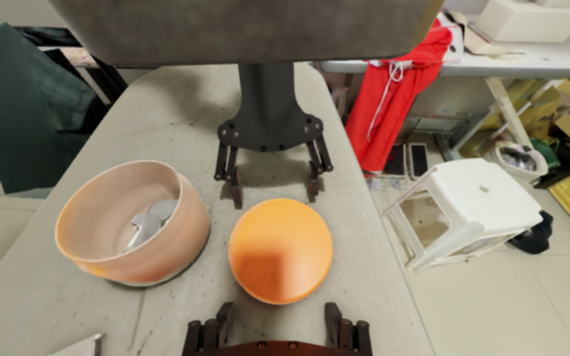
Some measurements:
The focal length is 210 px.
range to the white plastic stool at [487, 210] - 69.4 centimeters
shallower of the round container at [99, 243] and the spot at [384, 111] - the round container at [99, 243]
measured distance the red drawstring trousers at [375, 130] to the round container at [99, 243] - 94.1 centimeters
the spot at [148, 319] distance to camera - 15.6 centimeters
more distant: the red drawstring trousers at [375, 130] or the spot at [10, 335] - the red drawstring trousers at [375, 130]
